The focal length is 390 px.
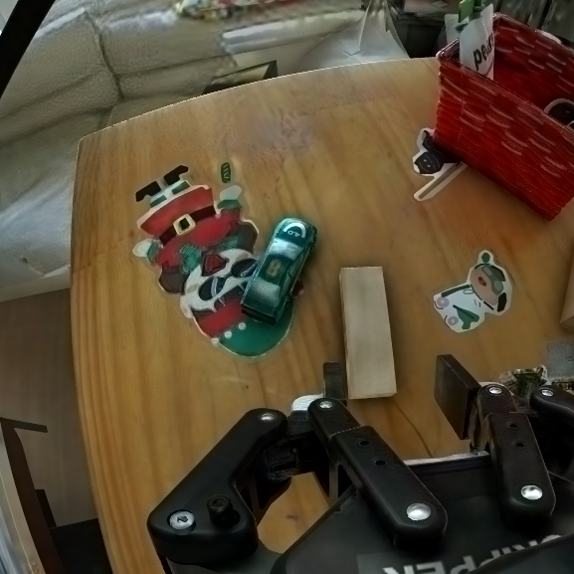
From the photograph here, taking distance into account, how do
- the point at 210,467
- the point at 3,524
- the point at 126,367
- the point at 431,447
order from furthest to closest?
the point at 3,524 → the point at 126,367 → the point at 431,447 → the point at 210,467

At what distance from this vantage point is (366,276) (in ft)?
0.738

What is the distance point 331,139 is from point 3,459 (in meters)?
0.638

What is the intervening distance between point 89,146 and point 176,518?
34.8cm

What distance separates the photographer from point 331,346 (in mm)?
225

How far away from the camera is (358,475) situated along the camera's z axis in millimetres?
77

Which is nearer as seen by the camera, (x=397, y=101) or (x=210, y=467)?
(x=210, y=467)

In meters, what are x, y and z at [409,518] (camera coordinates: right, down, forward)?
(0.023, 0.043, 0.060)

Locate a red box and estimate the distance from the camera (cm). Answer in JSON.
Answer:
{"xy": [510, 144], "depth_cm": 22.7}

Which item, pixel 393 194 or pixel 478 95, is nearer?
pixel 478 95

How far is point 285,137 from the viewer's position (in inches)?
11.63

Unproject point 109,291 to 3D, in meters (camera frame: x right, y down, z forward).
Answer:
(-0.123, 0.002, 0.251)

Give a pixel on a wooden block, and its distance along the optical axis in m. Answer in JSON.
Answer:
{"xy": [360, 287], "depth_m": 0.222}

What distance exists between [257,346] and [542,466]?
7.00 inches

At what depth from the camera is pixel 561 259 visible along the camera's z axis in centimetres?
23.7

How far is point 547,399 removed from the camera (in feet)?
0.335

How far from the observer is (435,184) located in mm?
268

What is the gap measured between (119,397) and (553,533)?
0.759 ft

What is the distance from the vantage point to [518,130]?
0.211 metres
